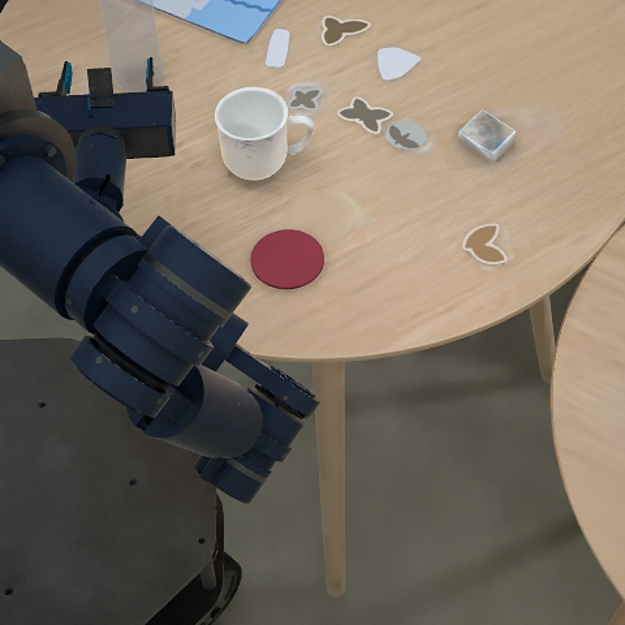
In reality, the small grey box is seven centimetres wide.
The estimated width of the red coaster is nine centimetres.
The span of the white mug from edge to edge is nine centimetres.
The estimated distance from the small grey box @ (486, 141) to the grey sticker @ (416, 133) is ten centimetres.
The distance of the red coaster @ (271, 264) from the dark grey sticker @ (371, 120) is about twenty-eight centimetres.
